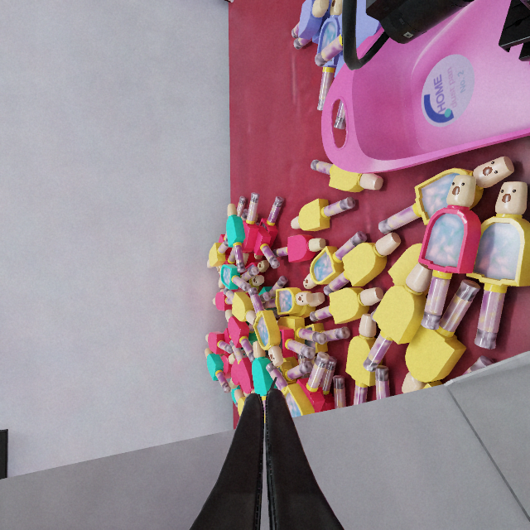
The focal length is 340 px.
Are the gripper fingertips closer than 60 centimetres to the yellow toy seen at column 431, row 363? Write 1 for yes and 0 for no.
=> 1
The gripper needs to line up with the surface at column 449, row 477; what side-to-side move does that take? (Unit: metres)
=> 0.11 metres to the right
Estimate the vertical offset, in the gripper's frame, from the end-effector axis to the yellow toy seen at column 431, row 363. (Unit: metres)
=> 0.25 metres down
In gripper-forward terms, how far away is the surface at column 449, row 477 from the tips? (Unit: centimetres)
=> approx. 4 centimetres
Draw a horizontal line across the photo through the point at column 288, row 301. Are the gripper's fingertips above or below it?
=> below
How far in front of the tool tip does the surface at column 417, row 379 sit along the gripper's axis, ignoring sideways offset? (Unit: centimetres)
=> approx. 26 centimetres
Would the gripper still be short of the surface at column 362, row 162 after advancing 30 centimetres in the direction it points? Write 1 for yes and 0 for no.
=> 1
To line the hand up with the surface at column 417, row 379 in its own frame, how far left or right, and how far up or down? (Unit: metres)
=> 0.21 metres to the right / 0.29 metres down
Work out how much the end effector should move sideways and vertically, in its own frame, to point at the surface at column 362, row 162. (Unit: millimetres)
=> 137 millimetres to the right / 32 millimetres down
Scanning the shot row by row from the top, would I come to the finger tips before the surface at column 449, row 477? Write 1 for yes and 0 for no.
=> 1
